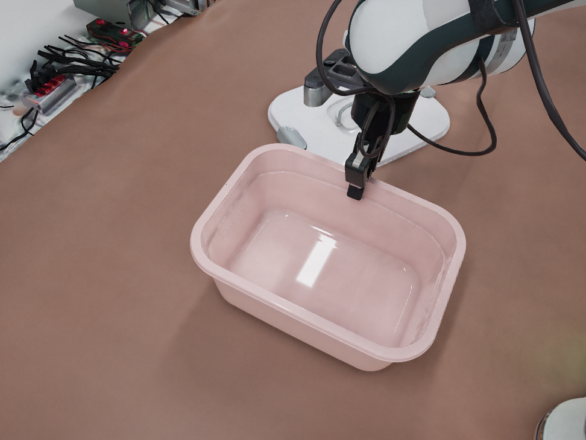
Tell me how far into the scene the light pink box located at (301, 239) sits, measured from the camera. In meters, please.
0.804 m

Tell me the distance from the viewpoint to the spot at pixel (427, 326). In meters, please.
0.581 m

Between the spot at pixel (96, 90) and the spot at pixel (344, 353), which is nearer the lens?
the spot at pixel (344, 353)

Find the depth of the spot at pixel (150, 137). In meters, please.
0.912 m

what is distance of the spot at pixel (514, 346) to the camera
In meters, please.
0.734 m

Say the depth of the spot at pixel (57, 280). In meters, please.
0.747 m

what is distance of the spot at pixel (345, 364) to the camera
In meters, please.
0.704 m

